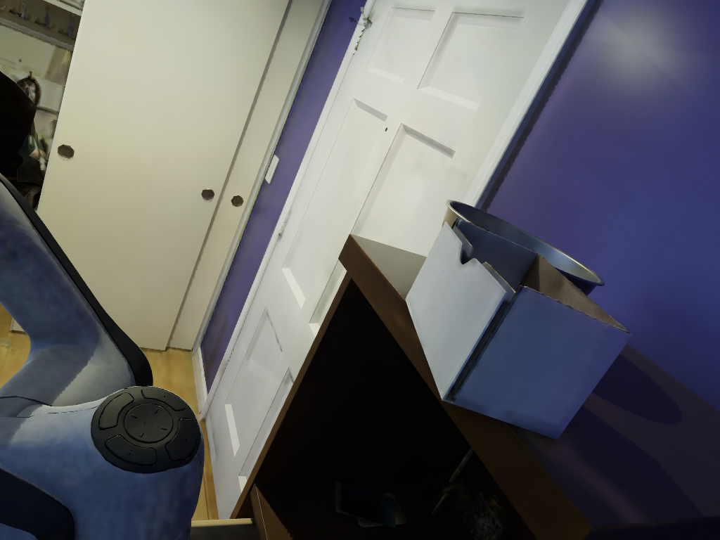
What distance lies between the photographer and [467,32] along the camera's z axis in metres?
1.185

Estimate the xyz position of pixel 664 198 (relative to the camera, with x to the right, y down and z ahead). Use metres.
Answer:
(0.431, -0.101, 0.673)

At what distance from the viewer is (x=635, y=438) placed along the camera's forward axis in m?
0.370

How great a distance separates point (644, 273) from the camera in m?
0.673

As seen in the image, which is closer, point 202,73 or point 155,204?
point 202,73

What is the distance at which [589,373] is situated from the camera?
0.292m

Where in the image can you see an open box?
[515, 366]

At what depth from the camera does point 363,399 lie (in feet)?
2.154

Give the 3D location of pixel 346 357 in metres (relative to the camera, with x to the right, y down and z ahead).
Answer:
(-0.018, 0.112, 0.607)

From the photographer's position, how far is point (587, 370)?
29.1 centimetres

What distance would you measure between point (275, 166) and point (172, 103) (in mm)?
497

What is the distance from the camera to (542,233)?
2.754 feet

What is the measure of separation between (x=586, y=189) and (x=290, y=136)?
158.3 cm

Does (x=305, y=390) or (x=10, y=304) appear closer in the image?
(x=10, y=304)

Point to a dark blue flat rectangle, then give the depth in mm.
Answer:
(365, 498), 707 mm

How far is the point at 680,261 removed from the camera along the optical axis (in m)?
0.637

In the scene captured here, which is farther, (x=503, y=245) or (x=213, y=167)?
(x=213, y=167)

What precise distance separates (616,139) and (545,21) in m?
0.339

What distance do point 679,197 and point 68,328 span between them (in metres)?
0.744
